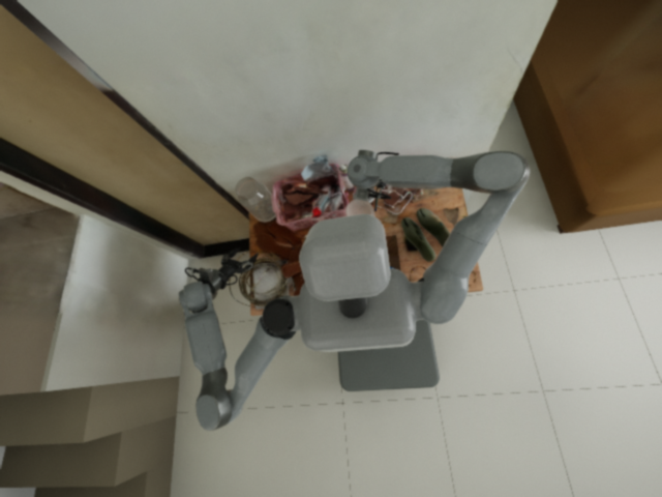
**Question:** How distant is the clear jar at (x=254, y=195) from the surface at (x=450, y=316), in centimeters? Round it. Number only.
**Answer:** 102

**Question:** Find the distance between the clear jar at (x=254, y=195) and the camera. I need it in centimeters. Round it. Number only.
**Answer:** 142

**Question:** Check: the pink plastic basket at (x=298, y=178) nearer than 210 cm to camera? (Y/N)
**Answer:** Y

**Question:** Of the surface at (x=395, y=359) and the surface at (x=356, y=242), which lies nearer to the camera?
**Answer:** surface at (x=356, y=242)

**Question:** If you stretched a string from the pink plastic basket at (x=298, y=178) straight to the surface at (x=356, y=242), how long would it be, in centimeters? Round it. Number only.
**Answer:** 111

